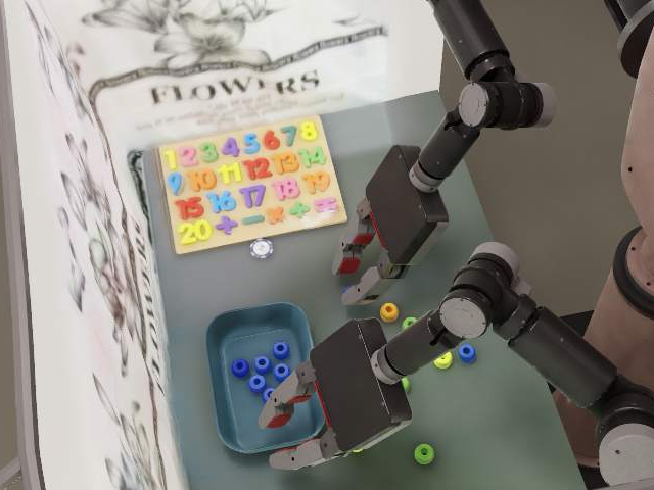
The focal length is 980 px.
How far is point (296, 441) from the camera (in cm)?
141.2
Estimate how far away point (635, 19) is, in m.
1.24
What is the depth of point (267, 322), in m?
1.55
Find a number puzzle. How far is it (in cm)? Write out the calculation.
Pixel: (277, 189)
Edges: (167, 201), (333, 168)
Size in the image = sqrt((333 - 167)^2 + (201 - 168)^2) = 169 px
Physical size: about 29.5 cm
Depth = focal length * physical size / size in the image = 980 * 29.5 / 169 = 171.1 cm
